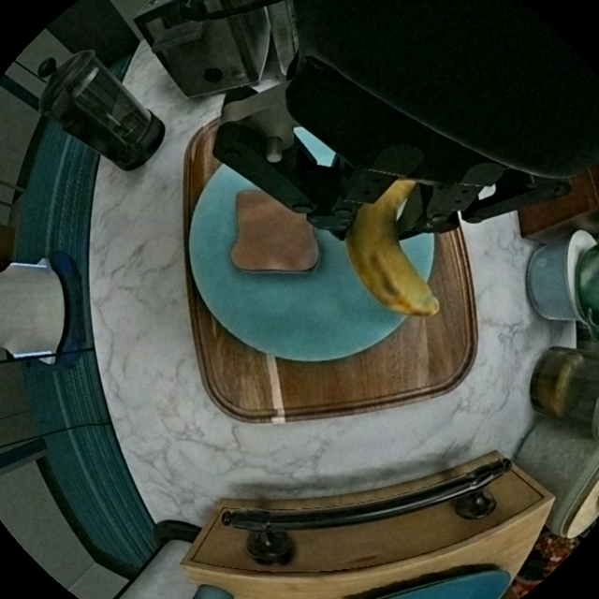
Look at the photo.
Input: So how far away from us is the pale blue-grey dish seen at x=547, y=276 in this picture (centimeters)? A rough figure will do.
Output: 21 centimeters
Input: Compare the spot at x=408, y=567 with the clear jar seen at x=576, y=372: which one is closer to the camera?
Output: the spot at x=408, y=567
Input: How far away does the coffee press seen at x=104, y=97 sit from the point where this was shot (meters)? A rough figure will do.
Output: 0.17 meters
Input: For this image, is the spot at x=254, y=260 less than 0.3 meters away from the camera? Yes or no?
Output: yes
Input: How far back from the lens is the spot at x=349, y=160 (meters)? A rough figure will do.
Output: 0.07 meters
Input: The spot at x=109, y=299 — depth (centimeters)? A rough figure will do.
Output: 30 centimeters
